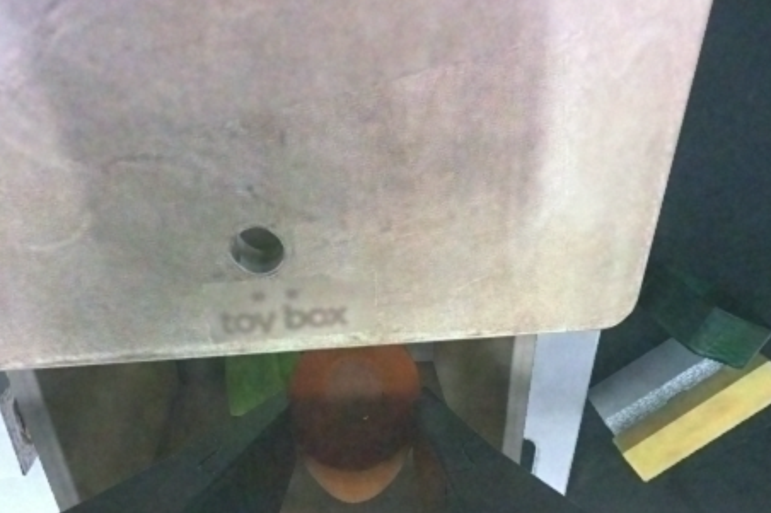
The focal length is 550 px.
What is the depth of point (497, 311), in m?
0.111
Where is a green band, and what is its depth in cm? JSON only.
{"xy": [701, 305], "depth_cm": 21.7}
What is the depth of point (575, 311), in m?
0.113
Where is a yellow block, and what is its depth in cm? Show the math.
Location: (647, 449)
Endpoints: (685, 390), (715, 437)
Size in pixels = sqrt((715 - 685)^2 + (437 - 390)^2) = 56 px
True size: about 2.7 cm
Distance from the camera = focal length * true size / size in pixels = 550 * 2.7 / 56 = 26.5 cm
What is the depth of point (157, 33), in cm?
8.0
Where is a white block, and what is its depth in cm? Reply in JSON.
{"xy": [659, 368], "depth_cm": 25.7}
